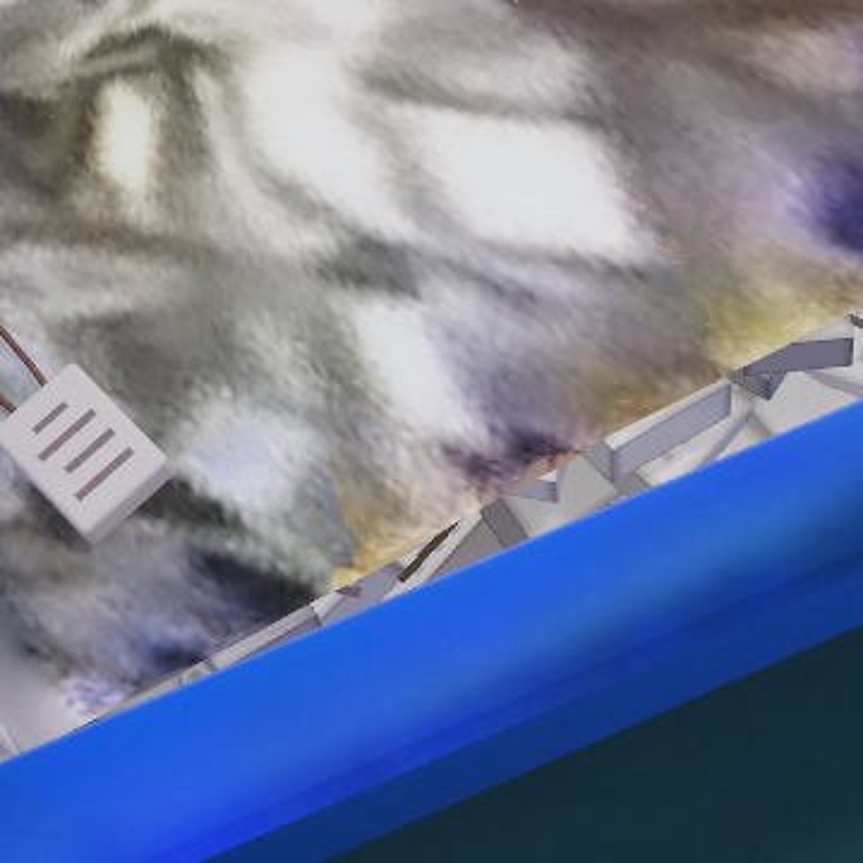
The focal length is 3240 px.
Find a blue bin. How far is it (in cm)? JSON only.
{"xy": [233, 782], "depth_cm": 26.2}
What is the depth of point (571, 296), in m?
0.309
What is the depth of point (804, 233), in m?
0.312
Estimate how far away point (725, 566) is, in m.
0.272
